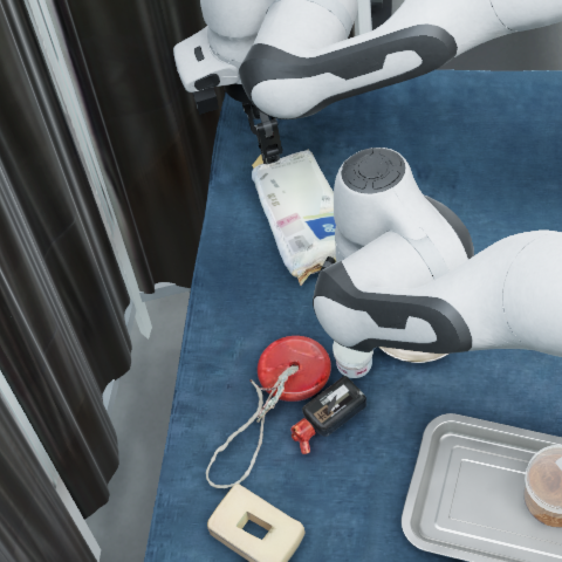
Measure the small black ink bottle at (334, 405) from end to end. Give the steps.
Real size ≈ 7.7 cm
Endpoints: (311, 424), (358, 388)
Size in the image = sqrt((358 - 311)^2 + (424 - 388)^2) = 59 px
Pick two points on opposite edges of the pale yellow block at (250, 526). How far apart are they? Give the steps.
Real size ≈ 11.2 cm
Endpoints: (217, 506), (293, 553)
Size in the image = sqrt((293 - 217)^2 + (553 - 506)^2) = 89 px
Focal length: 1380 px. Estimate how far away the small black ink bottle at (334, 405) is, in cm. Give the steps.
Depth = focal length * real size / size in the image = 1380 * 7.7 / 59 = 180.1 cm
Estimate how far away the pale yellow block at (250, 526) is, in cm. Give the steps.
Depth = focal length * real size / size in the image = 1380 * 11.2 / 89 = 173.7 cm
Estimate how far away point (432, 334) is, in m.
1.309
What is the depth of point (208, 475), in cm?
178.4
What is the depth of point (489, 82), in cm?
204.7
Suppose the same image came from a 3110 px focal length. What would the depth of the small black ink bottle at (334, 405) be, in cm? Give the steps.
Depth = focal length * real size / size in the image = 3110 * 7.7 / 59 = 405.9 cm
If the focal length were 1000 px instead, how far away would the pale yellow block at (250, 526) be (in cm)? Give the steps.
Depth = focal length * real size / size in the image = 1000 * 11.2 / 89 = 125.8 cm
